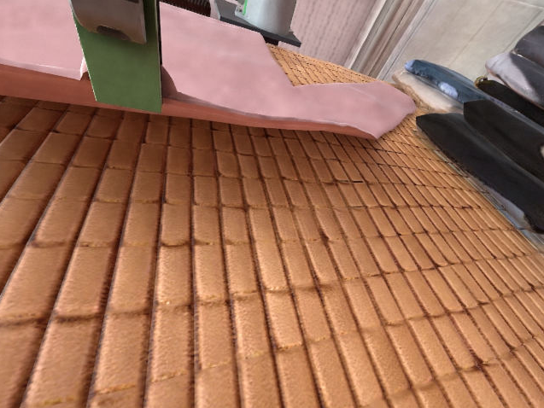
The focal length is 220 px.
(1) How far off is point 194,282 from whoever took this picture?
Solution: 0.14 metres.
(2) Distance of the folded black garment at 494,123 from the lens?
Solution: 0.36 metres.
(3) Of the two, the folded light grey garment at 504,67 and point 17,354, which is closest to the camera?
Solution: Point 17,354.
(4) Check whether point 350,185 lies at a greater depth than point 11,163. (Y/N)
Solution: Y.
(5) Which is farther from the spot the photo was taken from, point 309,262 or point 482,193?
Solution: Point 482,193.
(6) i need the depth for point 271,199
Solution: 0.20 metres.
